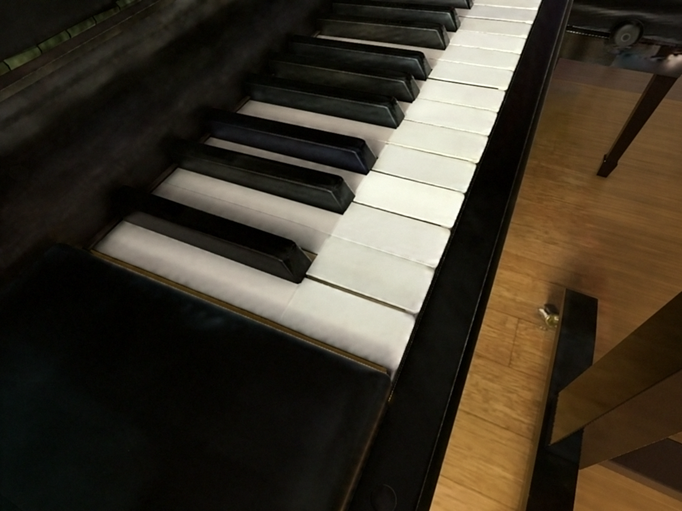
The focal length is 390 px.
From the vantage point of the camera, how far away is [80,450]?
0.366ft

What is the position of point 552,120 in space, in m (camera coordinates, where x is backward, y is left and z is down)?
(-1.443, -0.787, -0.503)

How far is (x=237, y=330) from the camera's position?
131 millimetres

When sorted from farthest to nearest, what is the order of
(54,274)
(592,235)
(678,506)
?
(592,235), (678,506), (54,274)

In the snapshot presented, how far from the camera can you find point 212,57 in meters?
0.217

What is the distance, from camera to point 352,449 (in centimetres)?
10.7

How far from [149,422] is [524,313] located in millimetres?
1005

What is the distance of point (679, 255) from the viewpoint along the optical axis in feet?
3.473

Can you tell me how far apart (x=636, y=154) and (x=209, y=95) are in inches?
61.31

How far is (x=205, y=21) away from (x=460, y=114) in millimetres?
149

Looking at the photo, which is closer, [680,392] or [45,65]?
[45,65]

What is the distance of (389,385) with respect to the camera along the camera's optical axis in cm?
12.0

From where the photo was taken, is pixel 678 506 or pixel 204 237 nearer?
pixel 204 237

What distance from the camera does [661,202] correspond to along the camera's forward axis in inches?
46.41

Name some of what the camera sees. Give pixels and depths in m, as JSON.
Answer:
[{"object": "white piano key", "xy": [459, 91], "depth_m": 0.232}]

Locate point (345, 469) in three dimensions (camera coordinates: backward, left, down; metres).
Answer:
(-0.105, -0.001, 0.058)

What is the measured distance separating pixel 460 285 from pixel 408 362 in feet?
0.145

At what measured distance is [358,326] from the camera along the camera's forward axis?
14.2 centimetres
